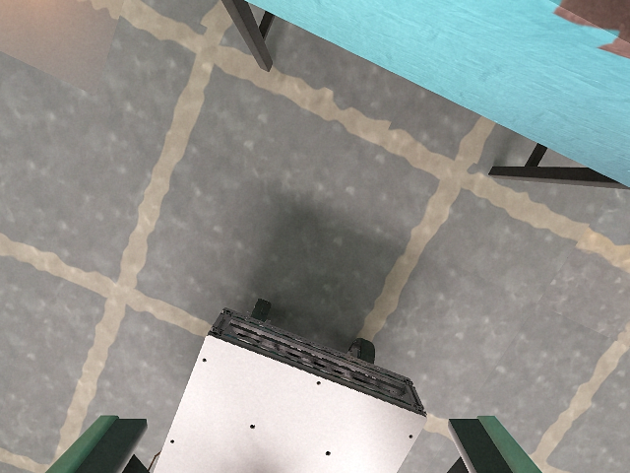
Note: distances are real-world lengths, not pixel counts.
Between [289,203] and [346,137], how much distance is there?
25.9cm

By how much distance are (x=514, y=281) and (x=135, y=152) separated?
4.086 feet

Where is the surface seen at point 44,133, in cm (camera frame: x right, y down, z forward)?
(-79.2, -30.2, 94.9)

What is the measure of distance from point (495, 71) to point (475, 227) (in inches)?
32.54

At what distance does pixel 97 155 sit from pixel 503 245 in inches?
50.03

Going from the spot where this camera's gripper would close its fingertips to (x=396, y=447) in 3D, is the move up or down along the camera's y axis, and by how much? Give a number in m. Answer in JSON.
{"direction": "down", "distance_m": 0.436}

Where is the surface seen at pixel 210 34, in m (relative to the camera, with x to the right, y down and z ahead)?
(-0.289, -0.554, 0.891)

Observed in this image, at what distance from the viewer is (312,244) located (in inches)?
40.21

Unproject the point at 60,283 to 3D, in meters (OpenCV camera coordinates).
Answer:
(-0.826, 0.152, 1.050)

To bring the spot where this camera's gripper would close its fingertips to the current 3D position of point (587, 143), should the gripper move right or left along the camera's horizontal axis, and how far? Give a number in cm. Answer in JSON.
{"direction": "right", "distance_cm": 27.9}

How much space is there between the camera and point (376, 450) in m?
0.75

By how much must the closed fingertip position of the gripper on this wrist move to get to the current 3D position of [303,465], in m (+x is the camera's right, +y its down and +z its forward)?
(-0.022, 0.484, 0.663)

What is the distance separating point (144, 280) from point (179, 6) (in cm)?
80.5

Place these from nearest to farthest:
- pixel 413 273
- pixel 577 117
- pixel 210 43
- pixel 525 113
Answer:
1. pixel 577 117
2. pixel 525 113
3. pixel 210 43
4. pixel 413 273

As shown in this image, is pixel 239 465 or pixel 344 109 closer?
pixel 239 465

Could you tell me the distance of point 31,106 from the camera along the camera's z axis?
93.3 cm

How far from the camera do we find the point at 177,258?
103.2 centimetres

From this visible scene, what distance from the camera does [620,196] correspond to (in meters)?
0.99

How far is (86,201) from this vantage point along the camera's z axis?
3.255 feet

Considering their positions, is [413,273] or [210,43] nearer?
[210,43]

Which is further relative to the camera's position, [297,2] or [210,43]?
[210,43]

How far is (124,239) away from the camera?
101.9 cm

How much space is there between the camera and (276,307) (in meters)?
1.07

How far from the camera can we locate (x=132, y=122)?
0.94 meters

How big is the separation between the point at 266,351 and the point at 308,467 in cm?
30.7

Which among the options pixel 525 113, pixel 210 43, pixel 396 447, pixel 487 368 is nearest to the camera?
pixel 525 113

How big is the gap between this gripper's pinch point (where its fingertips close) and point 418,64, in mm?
332
